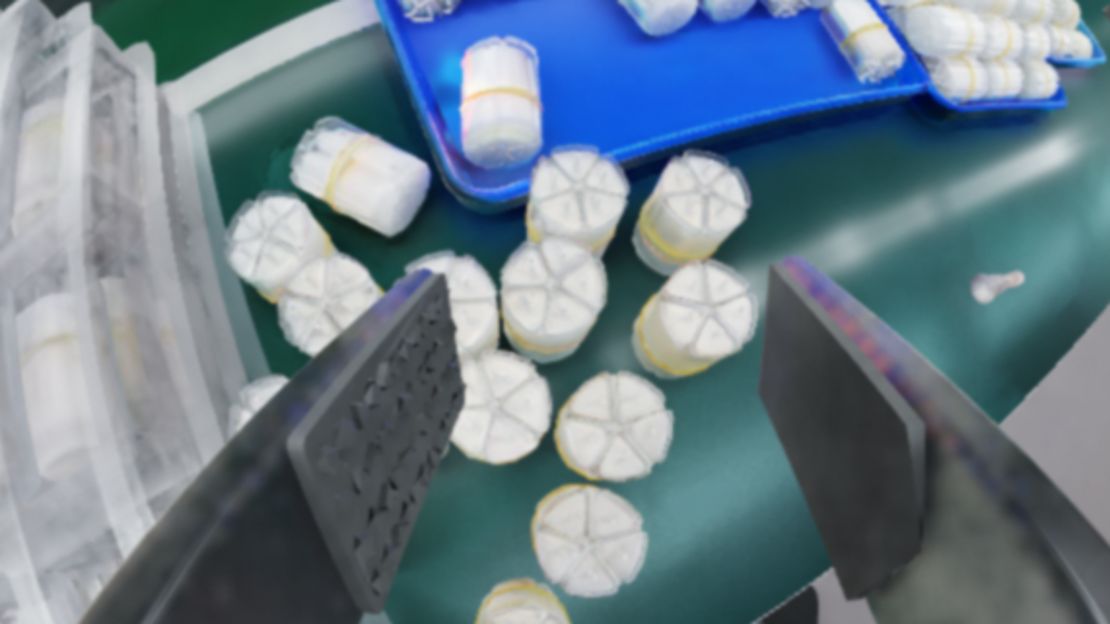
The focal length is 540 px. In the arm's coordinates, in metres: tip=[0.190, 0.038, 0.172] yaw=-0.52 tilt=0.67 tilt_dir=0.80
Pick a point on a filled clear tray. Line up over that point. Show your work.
Filled clear tray: pixel (127, 313)
Spot straight below the gripper: (548, 416)
Error right in the picture ≈ -0.152 m
Error up in the picture ≈ 0.024 m
Picture right, in the arm's axes = (cos(yaw), sin(yaw)) = (cos(-0.52), sin(-0.52)) = (0.868, -0.497)
Picture up, in the arm's axes = (-sin(yaw), cos(yaw)) = (0.497, 0.868)
Move = error right * picture right + error up * picture up = -0.152 * (0.868, -0.497) + 0.024 * (0.497, 0.868) = (-0.120, 0.096) m
Target = tip + move = (0.190, 0.038) + (-0.120, 0.096) = (0.070, 0.134) m
Distance to move = sqrt((-0.120)^2 + 0.096^2) = 0.154 m
Lined up before moving (within 0.02 m)? 0.154 >= 0.02, so no
